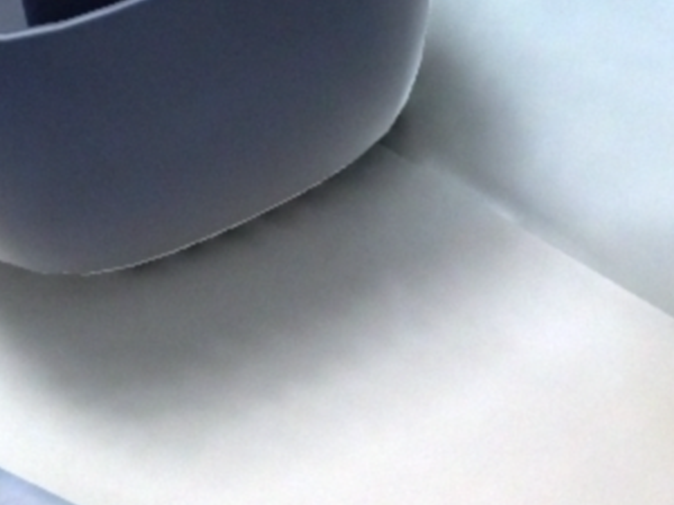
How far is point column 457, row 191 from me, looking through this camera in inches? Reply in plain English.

Point column 457, row 191 sits about 19.2 inches away.

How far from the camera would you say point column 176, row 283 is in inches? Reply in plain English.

Point column 176, row 283 sits about 19.0 inches away.

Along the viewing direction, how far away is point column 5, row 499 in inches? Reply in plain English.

The camera is 17.4 inches from point column 5, row 499.

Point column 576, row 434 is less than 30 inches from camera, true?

Yes

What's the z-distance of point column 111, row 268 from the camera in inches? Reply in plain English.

Somewhere near 18.9 inches.

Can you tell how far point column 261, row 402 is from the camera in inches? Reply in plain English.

I'd say 18.3 inches.

